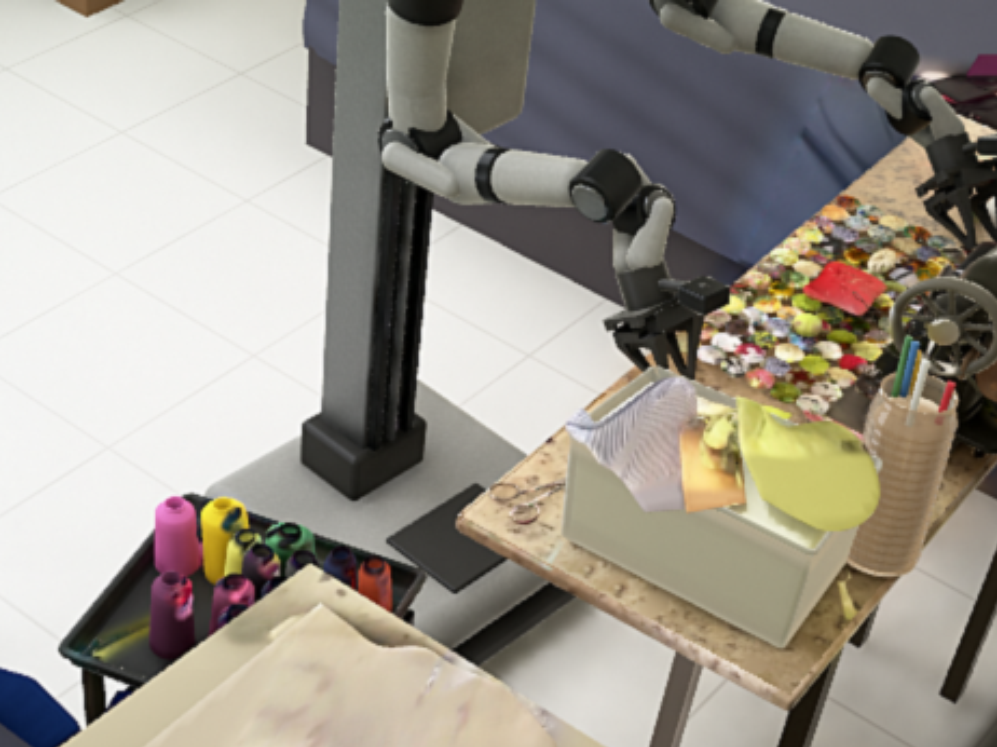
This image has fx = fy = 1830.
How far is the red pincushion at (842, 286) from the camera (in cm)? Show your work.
Actual size ≈ 7.7 cm
Endpoints: (818, 277), (875, 299)
Size in the image = √((875 − 818)² + (299 − 277)²) = 61 px
Depth = focal length × actual size ÷ size in the image = 1830 × 7.7 ÷ 61 = 231.0 cm
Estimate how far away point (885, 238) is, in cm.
241.6
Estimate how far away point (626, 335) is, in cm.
205.0
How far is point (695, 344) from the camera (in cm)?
206.7
